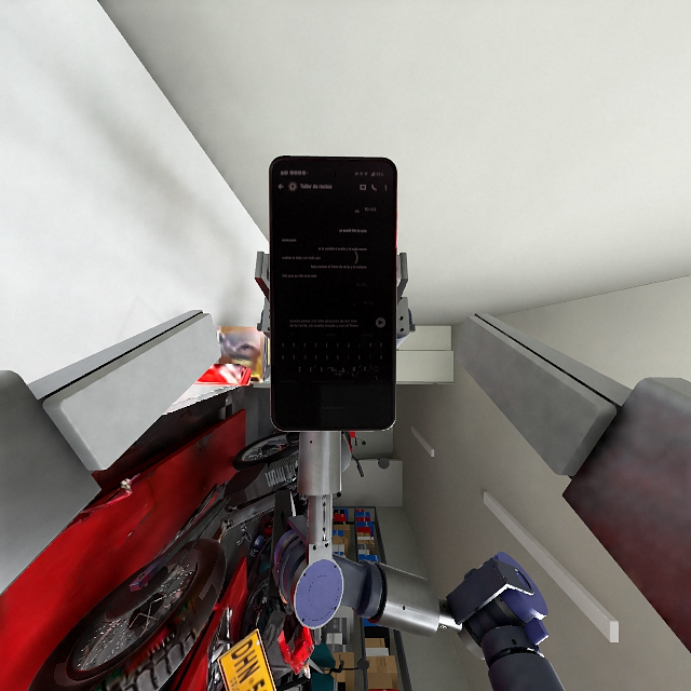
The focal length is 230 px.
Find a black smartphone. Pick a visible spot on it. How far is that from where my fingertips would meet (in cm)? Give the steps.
Where the fingertips would meet: at (338, 336), depth ≈ 8.6 cm
Black smartphone: at (336, 348), depth ≈ 14.3 cm
Ahead = object depth − fingertip depth = 14.3 − 8.6 = 5.7 cm
Right of the fingertips ≈ -0.3 cm
Down from the fingertips ≈ 0.5 cm
Distance = √(ahead² + right² + down²) = √(5.7² + (-0.3)² + 0.5²) = 5.7 cm
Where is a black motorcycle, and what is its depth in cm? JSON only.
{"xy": [147, 664], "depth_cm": 71.8}
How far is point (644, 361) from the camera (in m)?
1.216
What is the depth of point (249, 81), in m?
0.294
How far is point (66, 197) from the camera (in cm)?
19.0
